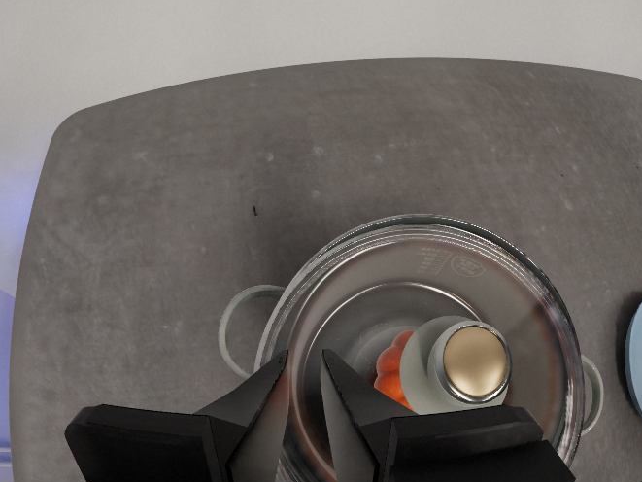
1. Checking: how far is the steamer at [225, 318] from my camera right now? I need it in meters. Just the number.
0.249
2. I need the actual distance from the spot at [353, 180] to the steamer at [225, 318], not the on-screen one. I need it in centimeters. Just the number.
26.9
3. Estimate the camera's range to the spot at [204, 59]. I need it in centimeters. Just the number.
52.4
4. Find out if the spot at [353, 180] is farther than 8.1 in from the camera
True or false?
True.
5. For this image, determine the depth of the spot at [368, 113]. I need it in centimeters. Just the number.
51.9
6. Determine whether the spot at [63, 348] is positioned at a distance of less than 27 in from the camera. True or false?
True.
